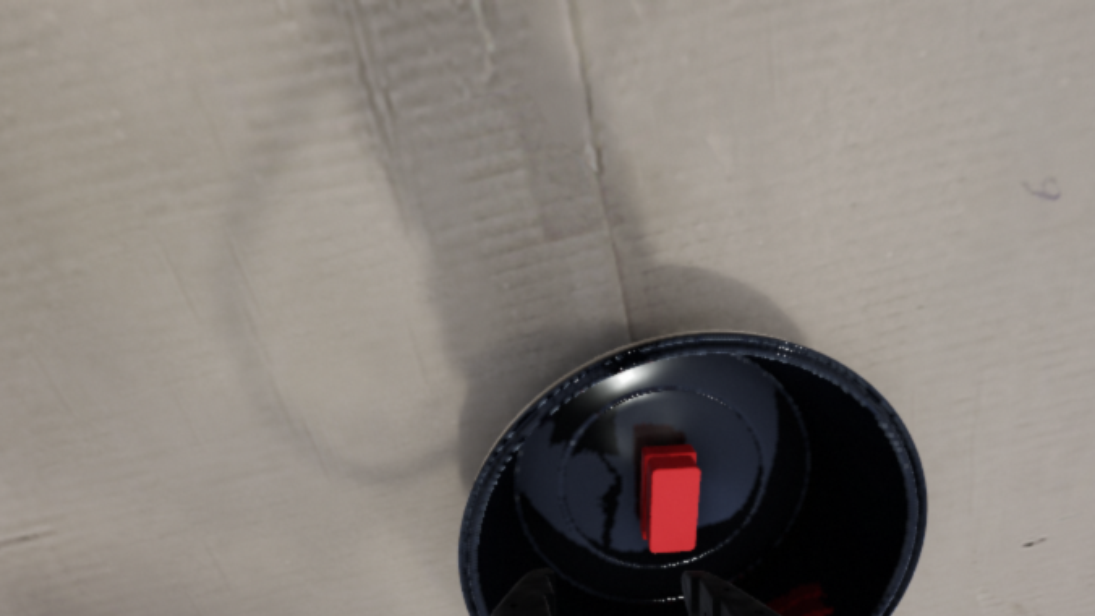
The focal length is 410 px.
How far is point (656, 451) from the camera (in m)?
0.153
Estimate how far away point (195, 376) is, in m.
0.145
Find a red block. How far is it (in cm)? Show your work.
Position in the image: (669, 534)
Edges: (669, 446), (669, 552)
Size in the image = 552 - 446 = 106 px
Actual size ≈ 4.0 cm
Distance from the camera = focal length * actual size / size in the image = 410 * 4.0 / 106 = 15.5 cm
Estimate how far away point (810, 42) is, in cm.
12.7
